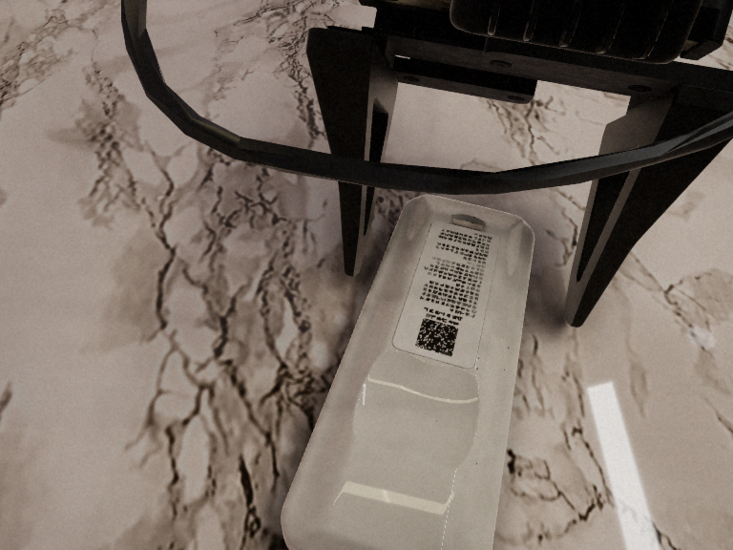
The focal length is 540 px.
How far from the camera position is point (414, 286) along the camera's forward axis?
0.549 ft

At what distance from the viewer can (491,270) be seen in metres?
0.174

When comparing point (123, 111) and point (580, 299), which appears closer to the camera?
point (580, 299)

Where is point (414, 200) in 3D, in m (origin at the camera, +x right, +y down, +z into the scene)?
(0.019, -0.029, 0.209)

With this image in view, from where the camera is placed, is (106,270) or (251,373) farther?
(106,270)

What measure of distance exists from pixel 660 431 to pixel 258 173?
18.2cm

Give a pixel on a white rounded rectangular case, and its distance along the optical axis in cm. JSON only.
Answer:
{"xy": [433, 475], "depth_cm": 12.9}

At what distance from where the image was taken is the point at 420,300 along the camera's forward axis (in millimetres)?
164

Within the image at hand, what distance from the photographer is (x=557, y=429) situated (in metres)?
0.164

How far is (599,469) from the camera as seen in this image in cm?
15.7

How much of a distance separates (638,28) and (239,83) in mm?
245

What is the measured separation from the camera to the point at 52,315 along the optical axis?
18.2cm

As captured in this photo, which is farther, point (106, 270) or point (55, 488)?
point (106, 270)

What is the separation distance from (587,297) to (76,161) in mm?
214

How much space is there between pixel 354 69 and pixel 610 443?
0.134 metres

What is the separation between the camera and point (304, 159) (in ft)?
0.296

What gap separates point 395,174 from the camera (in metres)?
0.093

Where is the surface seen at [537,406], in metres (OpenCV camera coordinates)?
(0.054, 0.041, 0.169)
